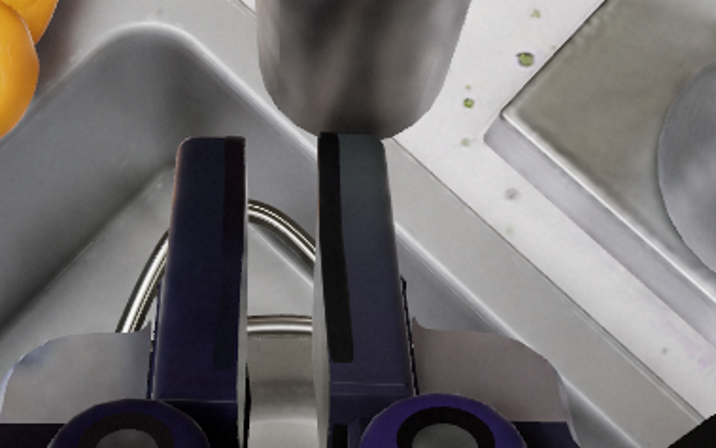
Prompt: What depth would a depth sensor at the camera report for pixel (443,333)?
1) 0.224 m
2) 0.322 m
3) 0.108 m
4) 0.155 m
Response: 3)

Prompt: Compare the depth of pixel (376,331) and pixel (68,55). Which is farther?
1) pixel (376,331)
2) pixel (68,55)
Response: 2)

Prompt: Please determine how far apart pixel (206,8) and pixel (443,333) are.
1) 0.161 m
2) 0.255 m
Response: 1)

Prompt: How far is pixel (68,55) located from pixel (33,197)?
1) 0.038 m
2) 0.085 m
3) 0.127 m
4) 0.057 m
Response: 1)

